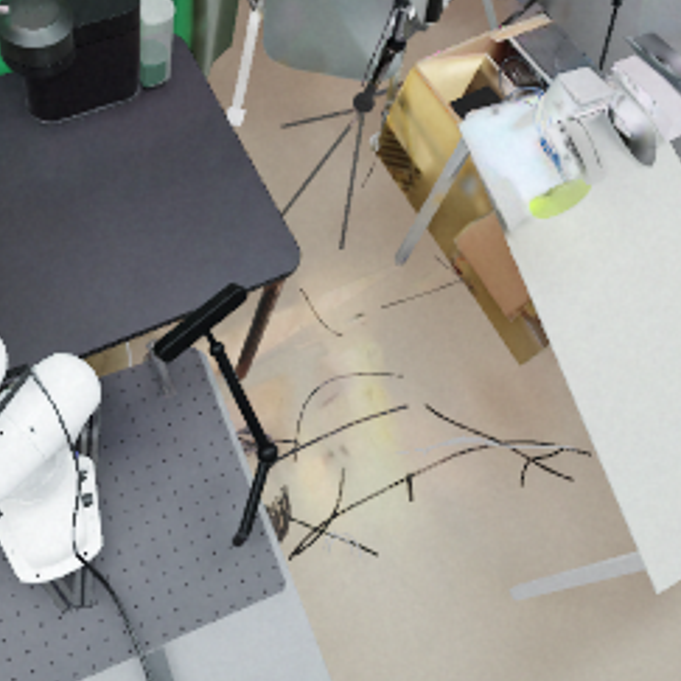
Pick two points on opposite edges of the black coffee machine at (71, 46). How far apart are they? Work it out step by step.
Real size ≈ 27.2 cm
Edges: (8, 68), (139, 24)
Size in the image = √((139 - 8)² + (68 - 24)²) = 138 px
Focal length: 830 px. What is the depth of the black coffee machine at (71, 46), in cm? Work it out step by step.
Depth = focal length · real size / size in the image = 830 · 27.2 / 138 = 163.6 cm
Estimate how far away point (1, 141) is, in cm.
179.3
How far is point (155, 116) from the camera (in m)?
1.889
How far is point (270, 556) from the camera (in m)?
1.464
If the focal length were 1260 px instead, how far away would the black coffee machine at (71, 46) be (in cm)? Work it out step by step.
Depth = focal length · real size / size in the image = 1260 · 27.2 / 138 = 248.3 cm
